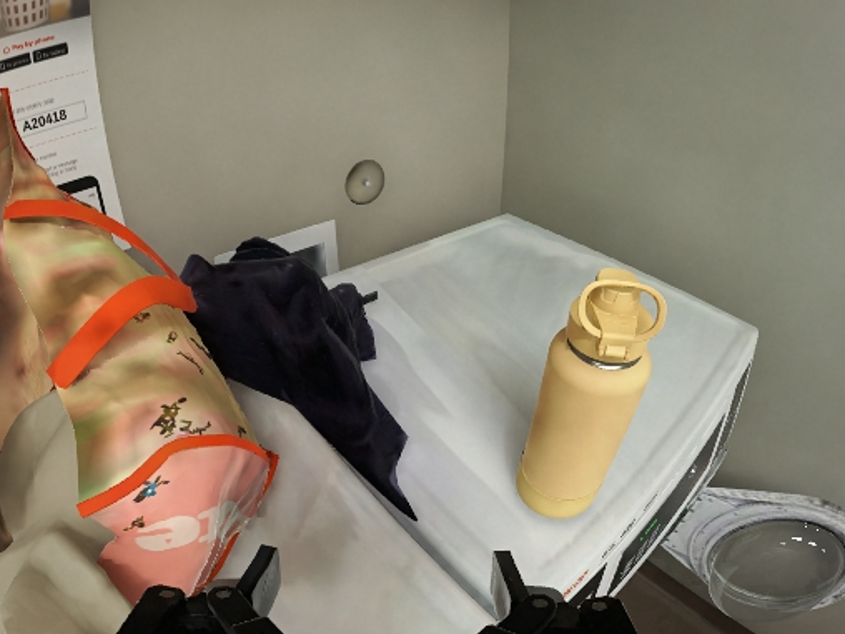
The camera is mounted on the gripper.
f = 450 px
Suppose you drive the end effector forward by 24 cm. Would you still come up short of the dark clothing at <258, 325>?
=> yep
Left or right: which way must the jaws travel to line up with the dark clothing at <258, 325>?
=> left
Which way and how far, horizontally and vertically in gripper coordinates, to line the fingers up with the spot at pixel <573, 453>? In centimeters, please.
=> 15.3 cm to the right, 1.7 cm down
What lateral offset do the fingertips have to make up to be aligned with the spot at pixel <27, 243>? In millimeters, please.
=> 379 mm to the left
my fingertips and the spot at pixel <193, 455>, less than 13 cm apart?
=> nope
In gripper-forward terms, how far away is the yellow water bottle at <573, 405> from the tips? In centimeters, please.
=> 16.1 cm
